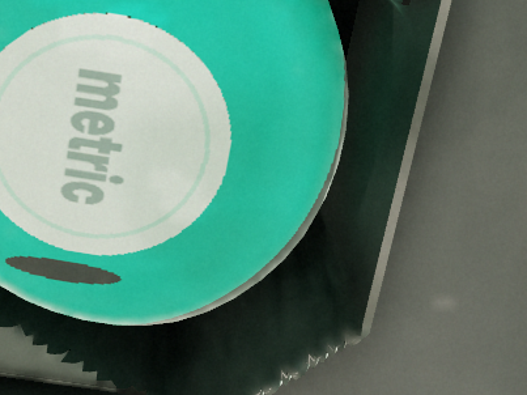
Only counting the approach direction, the spot at [92, 63] is forward of the fingertip plane by 0.04 m.
Along the tool axis, the green tape measure at [178, 128] sits beyond the tool tip by 0.04 m.
